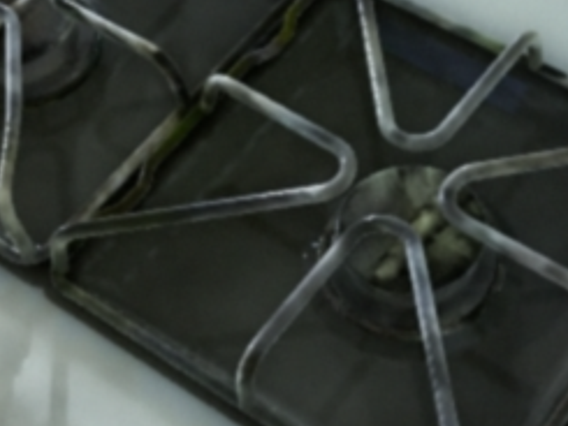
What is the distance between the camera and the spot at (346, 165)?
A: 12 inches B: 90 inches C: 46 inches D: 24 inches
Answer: D
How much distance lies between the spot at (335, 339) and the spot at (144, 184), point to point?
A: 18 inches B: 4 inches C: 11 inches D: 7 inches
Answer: B
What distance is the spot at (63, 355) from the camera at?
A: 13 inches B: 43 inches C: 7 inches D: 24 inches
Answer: D
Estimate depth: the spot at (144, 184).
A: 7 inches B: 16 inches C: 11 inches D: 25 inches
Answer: D
